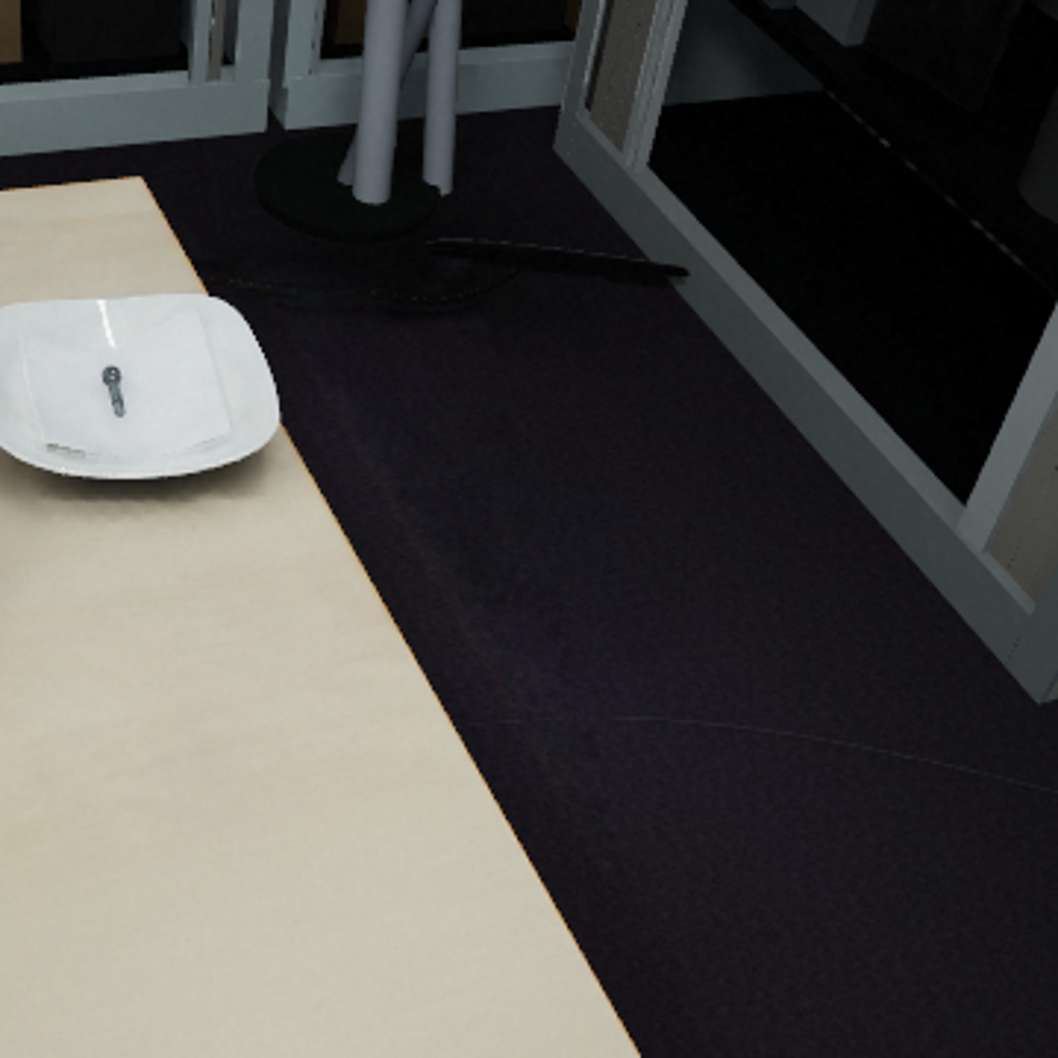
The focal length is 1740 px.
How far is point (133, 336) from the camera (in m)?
0.923
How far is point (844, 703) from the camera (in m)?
1.857
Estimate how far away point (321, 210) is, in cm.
241.3
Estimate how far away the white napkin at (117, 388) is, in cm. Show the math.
Actual size ≈ 9.6 cm
Edge pixels: (32, 403), (216, 373)
Apparent size = √((216 − 32)² + (403 − 373)²) = 186 px
Distance = focal length × actual size ÷ apparent size = 1740 × 9.6 ÷ 186 = 89.8 cm
